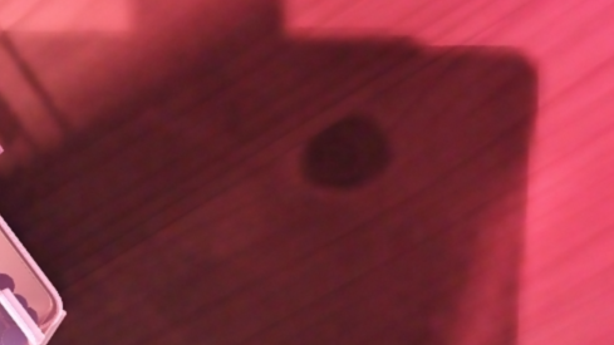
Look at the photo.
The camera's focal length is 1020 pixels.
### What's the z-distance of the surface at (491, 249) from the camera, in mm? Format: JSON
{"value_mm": 160}

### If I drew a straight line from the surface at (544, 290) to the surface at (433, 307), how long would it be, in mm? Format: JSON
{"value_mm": 18}

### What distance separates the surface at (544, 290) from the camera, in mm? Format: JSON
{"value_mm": 161}

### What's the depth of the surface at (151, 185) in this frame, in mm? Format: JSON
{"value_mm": 162}

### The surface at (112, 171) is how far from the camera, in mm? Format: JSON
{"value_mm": 162}

